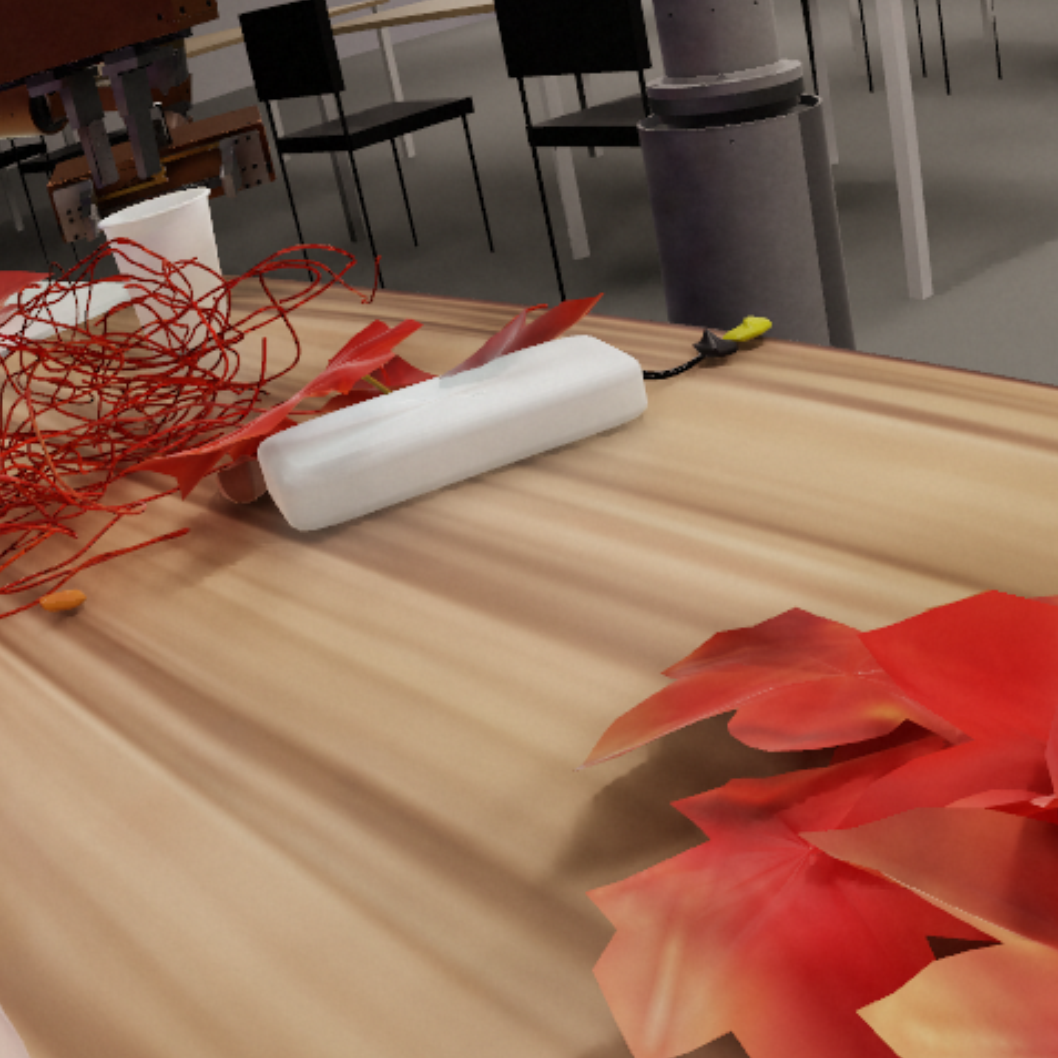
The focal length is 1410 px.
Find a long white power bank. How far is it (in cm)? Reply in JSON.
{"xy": [582, 393], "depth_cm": 53.7}
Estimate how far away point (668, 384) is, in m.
0.590
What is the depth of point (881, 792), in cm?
26.2
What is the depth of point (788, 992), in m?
0.234
